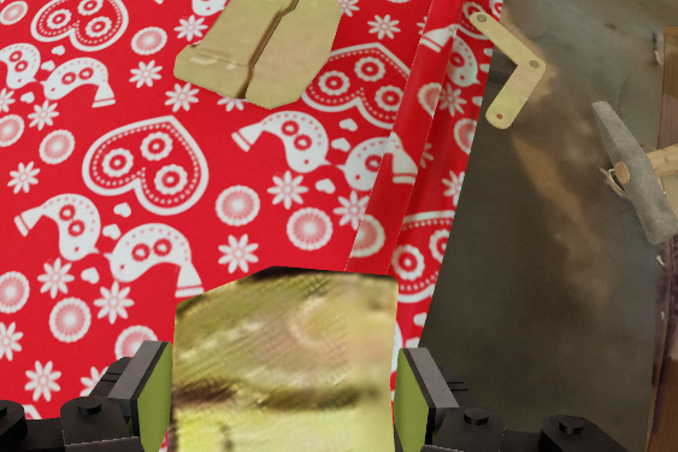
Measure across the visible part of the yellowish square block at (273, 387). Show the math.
True span ≈ 5.8 cm
Opposite edges: (172, 382), (391, 393)
Span in the image = sqrt((391 - 172)^2 + (393 - 382)^2) = 219 px
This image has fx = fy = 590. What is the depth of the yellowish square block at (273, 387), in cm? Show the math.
Depth = focal length * true span / span in the image = 590 * 5.8 / 219 = 15.6 cm
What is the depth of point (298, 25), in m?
0.302
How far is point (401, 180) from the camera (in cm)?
25.5
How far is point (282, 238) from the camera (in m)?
0.258
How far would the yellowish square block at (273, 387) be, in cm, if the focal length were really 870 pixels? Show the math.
Depth = focal length * true span / span in the image = 870 * 5.8 / 219 = 23.0 cm
